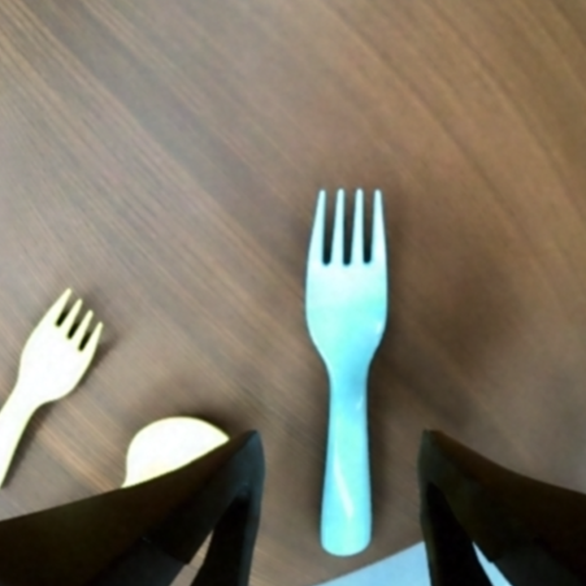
Tell the distance of the fingers tips to the light blue fork at (346, 289). Measure in millimetres.
49

Tell the distance of the fingers tips to the cream yellow fork at (38, 381). Measure in millimetres.
118

Tell the distance of the fingers tips to the point at (304, 237). Measure in millimetres.
63

Tell the distance of the fingers tips to the point at (472, 344). Measure in millimetres.
66

